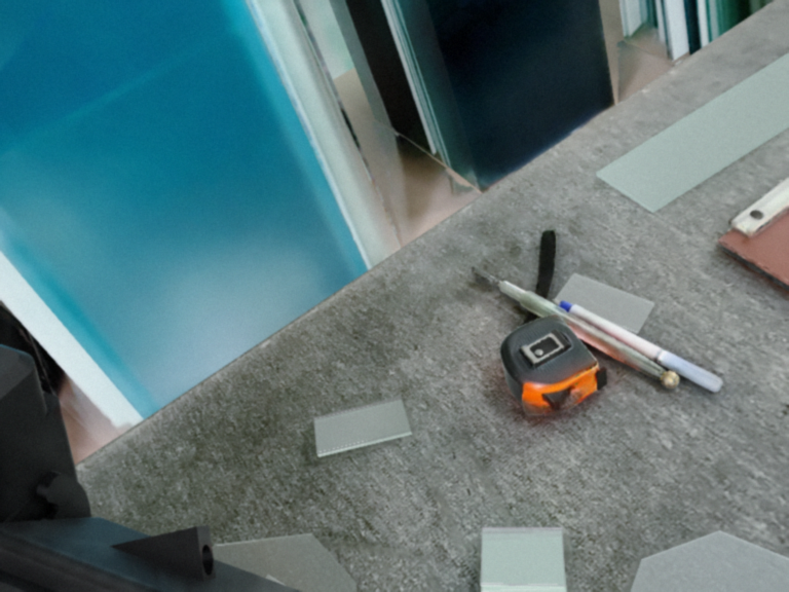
Please determine how far apart the white marker pen @ (677, 365) and the black orange tape measure @ (551, 378) are. Give it in centimeters. Number only.
9.4
What distance separates the white marker pen @ (677, 365) from the camera in centimeters? Number only.
51.0
Can you estimate how wide the stacked glass rectangles @ (536, 567) actually is in centimeters? Number only.
3.5
Need to know how long the stacked glass rectangles @ (536, 567) is before moving on. Give it in centimeters. Number only.
5.0
Can you tell how far the black orange tape measure @ (551, 378) is from the camera in centimeters? Number only.
49.8
